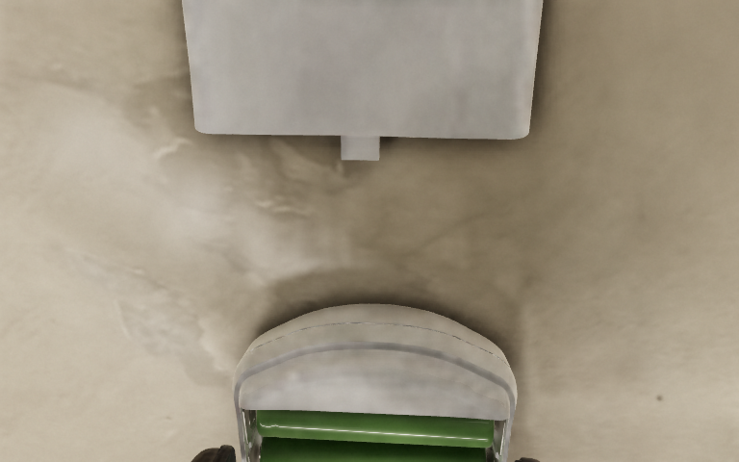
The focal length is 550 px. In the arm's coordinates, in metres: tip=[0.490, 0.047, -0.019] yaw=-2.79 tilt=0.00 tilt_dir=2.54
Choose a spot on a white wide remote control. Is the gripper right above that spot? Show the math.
White wide remote control: pixel (393, 369)
Spot straight below the gripper: (370, 454)
Offset right in the picture ≈ 0.004 m
Offset up in the picture ≈ 0.023 m
Picture right, in the arm's axes = (cos(yaw), sin(yaw)) = (cos(-2.79), sin(-2.79)) = (-0.939, -0.344)
Picture up, in the arm's axes = (-sin(yaw), cos(yaw)) = (0.344, -0.939)
Move = offset right × picture right + offset up × picture up = 0.004 × (-0.939, -0.344) + 0.023 × (0.344, -0.939) = (0.004, -0.023) m
Goal = tip + move = (0.490, 0.047) + (0.004, -0.023) = (0.494, 0.024) m
Length of the move = √(0.004² + (-0.023)²) = 0.023 m
Lined up (within 0.02 m)? 0.023 ≥ 0.02, so no
